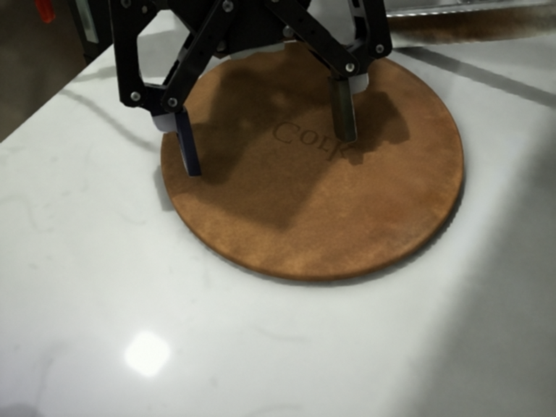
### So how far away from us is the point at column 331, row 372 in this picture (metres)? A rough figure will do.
About 0.32 m.

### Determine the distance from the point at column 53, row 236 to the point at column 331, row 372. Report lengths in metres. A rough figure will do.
About 0.17 m.

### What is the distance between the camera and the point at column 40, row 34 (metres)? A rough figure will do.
About 1.87 m.

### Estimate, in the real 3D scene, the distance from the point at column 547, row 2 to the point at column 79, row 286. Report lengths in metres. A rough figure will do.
About 0.31 m.

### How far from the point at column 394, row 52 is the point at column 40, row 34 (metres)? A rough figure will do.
About 1.65 m.

